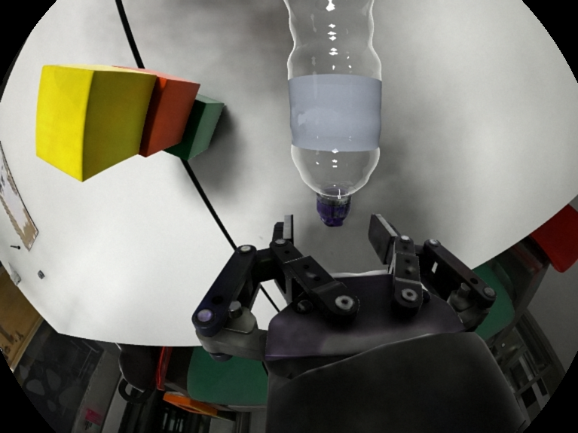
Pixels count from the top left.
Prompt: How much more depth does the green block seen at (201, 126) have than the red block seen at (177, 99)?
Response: 0.044 m

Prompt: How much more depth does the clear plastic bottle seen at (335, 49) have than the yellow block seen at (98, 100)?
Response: 0.050 m

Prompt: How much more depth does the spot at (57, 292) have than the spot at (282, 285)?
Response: 0.267 m

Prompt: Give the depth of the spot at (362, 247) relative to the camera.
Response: 0.266 m

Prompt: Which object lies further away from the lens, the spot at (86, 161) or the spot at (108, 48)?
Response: the spot at (108, 48)

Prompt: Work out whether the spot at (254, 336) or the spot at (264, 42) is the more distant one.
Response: the spot at (264, 42)

